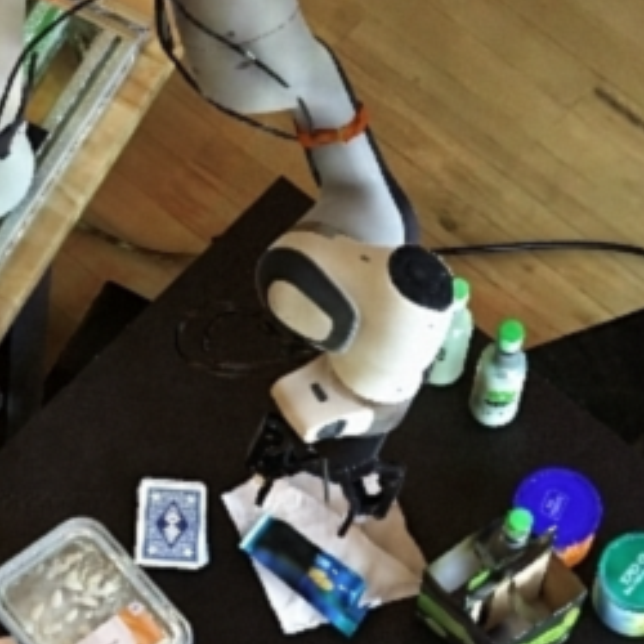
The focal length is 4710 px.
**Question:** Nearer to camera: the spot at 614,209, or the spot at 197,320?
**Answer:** spot at 197,320

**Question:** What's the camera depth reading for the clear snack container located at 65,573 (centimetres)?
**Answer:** 459

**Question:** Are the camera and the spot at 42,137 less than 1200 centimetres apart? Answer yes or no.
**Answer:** Yes.

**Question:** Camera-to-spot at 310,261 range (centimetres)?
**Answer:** 426

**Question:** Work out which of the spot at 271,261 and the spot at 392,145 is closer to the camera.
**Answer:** spot at 271,261

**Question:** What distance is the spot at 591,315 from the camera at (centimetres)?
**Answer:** 570

